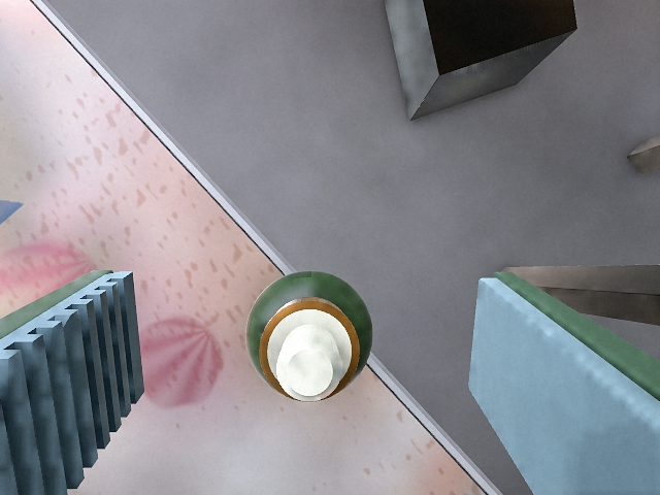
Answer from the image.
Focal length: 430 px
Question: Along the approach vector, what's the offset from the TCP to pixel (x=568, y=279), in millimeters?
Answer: 339mm or so.

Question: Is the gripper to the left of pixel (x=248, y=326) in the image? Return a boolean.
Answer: False

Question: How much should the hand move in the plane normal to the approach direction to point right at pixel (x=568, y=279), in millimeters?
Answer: Go 257mm to the right and 102mm down.

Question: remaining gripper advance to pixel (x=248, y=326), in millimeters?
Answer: 21mm forward.

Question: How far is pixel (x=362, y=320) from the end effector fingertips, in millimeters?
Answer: Distance is 24mm.

